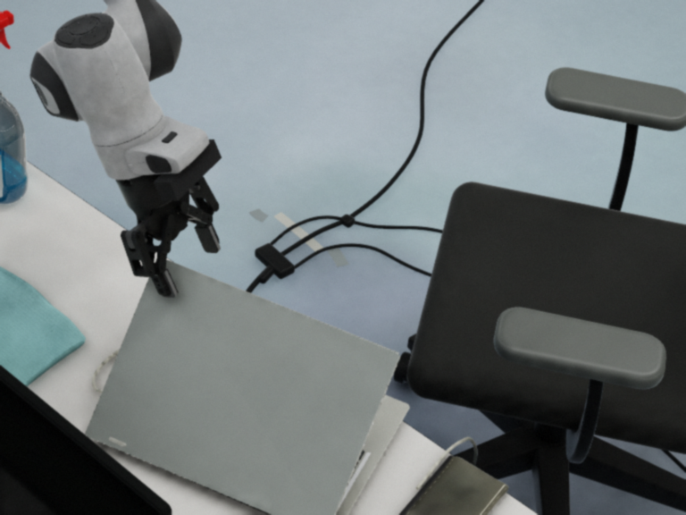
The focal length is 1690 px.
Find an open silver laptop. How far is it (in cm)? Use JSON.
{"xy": [220, 393], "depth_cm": 198.3}
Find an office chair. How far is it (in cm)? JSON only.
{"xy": [514, 265], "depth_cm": 271.6}
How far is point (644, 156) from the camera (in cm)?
372.9
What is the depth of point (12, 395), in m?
1.585
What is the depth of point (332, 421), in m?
1.954
